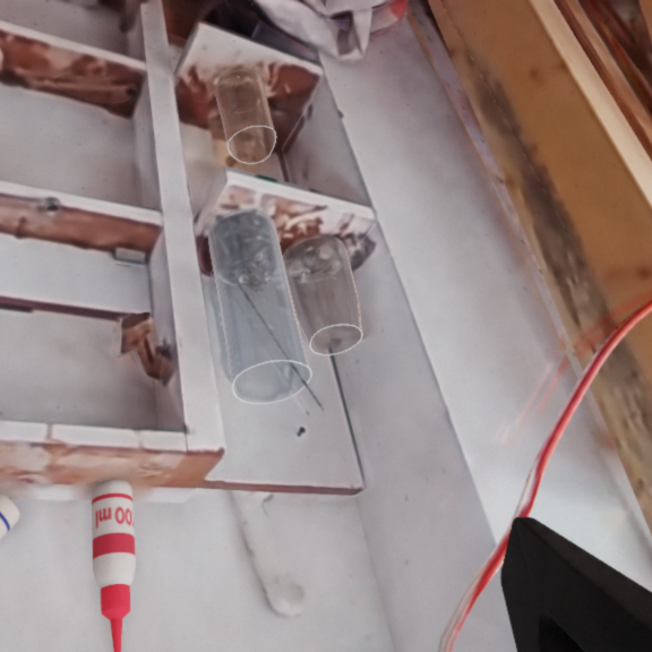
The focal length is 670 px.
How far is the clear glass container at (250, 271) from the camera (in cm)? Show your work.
Physical span ≈ 21.8 cm
Edges: (228, 211), (279, 401)
Span in pixels = √((279 - 228)² + (401 - 211)²) = 197 px
Distance = focal length · physical span / span in pixels = 670 · 21.8 / 197 = 74.1 cm
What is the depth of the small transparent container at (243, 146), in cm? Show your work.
Physical span ≈ 13.8 cm
Edges: (234, 67), (257, 162)
Span in pixels = √((257 - 234)² + (162 - 67)²) = 98 px
Distance = focal length · physical span / span in pixels = 670 · 13.8 / 98 = 94.3 cm
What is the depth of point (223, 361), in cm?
75.4
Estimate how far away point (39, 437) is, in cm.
56.1
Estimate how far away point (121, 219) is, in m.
0.753
